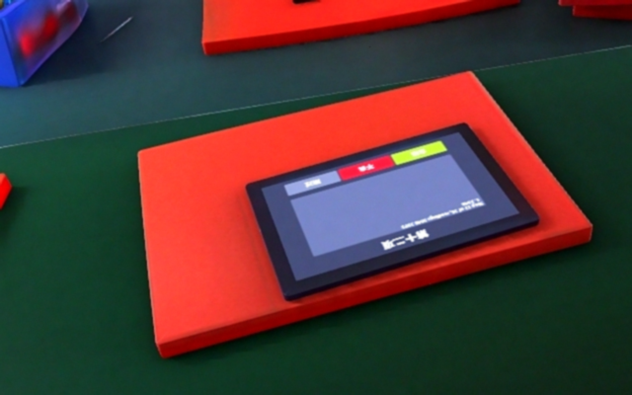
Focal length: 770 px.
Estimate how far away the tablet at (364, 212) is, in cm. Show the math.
Actual size ≈ 24.6 cm
Edges: (264, 243), (503, 170)
Size in pixels = sqrt((503 - 264)^2 + (243 - 170)^2) = 250 px
Depth = focal length * actual size / size in pixels = 770 * 24.6 / 250 = 75.8 cm
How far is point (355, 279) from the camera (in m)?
0.686
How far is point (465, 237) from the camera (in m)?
0.701
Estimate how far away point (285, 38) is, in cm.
103.7
